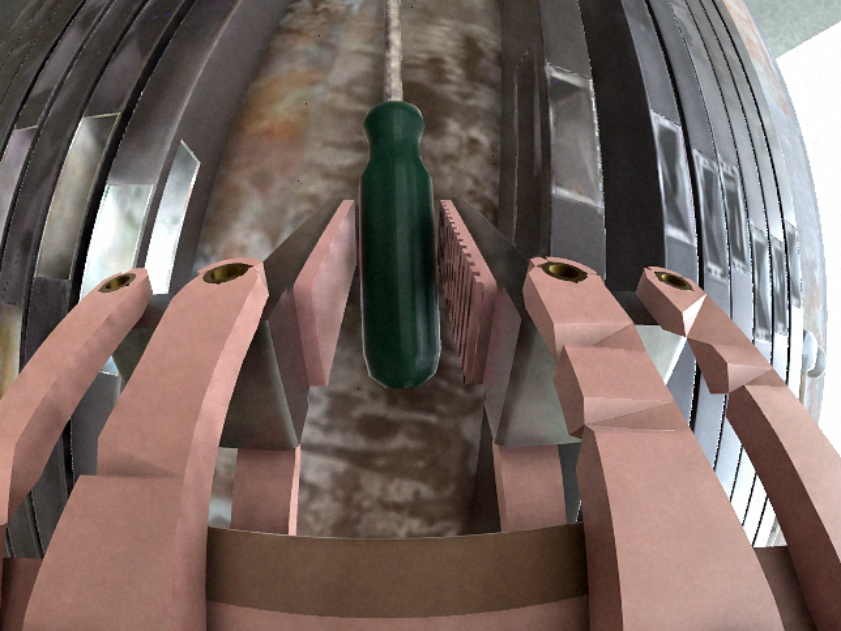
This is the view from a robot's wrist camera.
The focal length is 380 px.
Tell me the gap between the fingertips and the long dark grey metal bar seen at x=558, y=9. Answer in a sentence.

The Euclidean distance from the gripper fingertips to the long dark grey metal bar seen at x=558, y=9 is 0.108 m.

